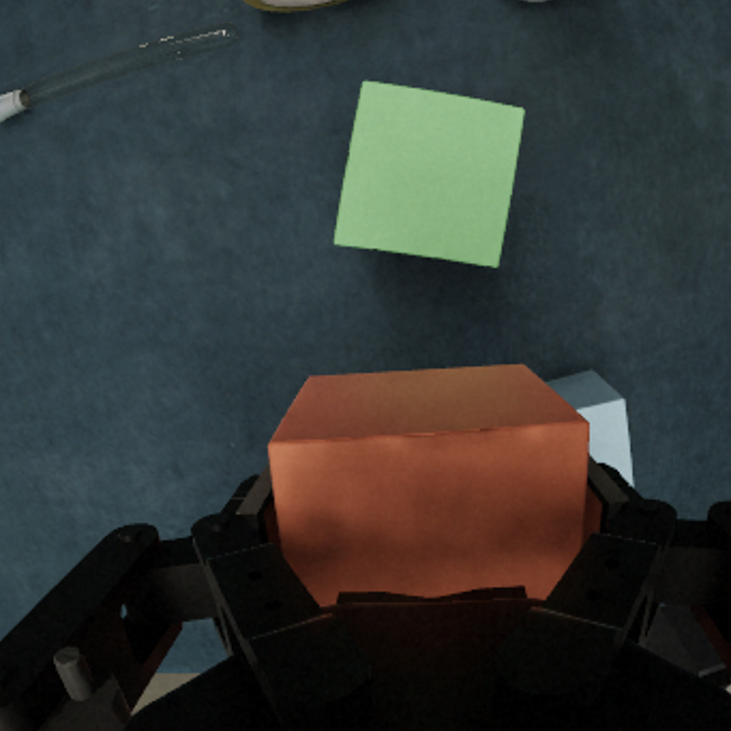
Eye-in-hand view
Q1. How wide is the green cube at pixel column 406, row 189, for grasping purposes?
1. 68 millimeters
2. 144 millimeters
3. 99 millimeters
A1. 1

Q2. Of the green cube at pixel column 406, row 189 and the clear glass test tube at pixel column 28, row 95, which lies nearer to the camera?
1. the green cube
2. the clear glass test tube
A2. 1

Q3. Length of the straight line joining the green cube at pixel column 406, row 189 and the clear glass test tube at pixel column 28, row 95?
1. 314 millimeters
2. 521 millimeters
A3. 1

